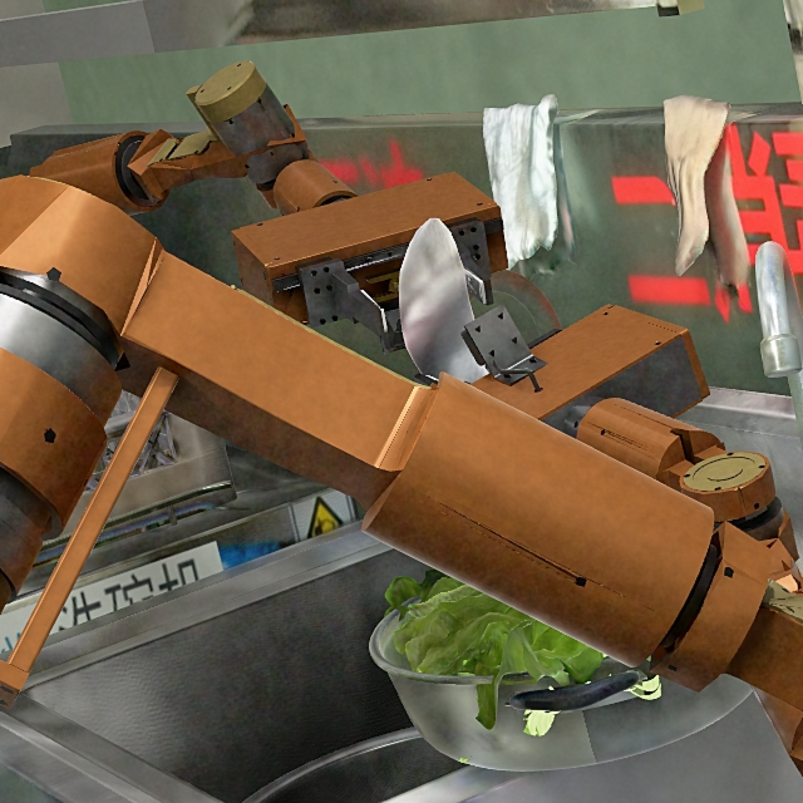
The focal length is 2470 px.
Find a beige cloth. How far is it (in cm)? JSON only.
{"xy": [700, 141], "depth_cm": 184.9}
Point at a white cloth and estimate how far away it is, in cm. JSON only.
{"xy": [528, 151], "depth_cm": 209.4}
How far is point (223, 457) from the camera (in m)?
2.24
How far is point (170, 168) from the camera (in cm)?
175.3
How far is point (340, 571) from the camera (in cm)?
212.8
